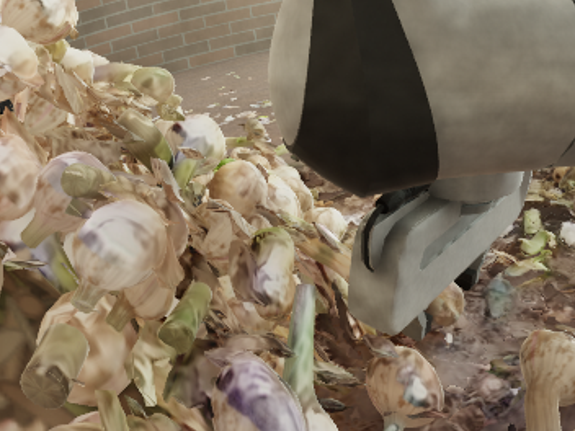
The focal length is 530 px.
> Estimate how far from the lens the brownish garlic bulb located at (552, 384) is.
27.6 cm
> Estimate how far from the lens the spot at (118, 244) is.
20.0 cm
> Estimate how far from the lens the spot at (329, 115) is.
17.7 cm
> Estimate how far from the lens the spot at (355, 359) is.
40.6 cm
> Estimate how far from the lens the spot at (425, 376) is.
31.2 cm
